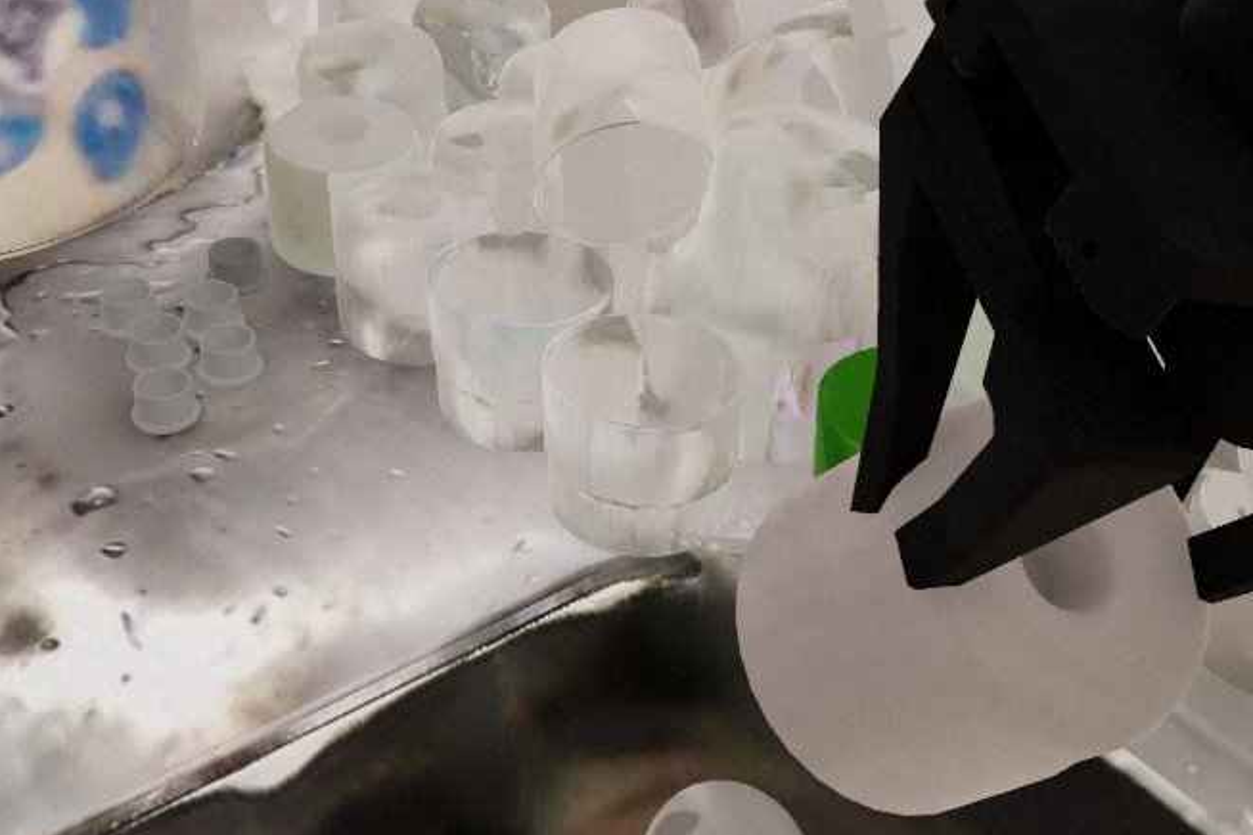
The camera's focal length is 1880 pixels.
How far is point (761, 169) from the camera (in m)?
0.557
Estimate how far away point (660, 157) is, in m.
0.664
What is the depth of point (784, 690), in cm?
30.8
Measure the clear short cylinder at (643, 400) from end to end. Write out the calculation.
Physical span: about 7.8 cm
Opposite edges: (643, 312), (643, 557)
Span in pixels = 557 - 312 = 245 px
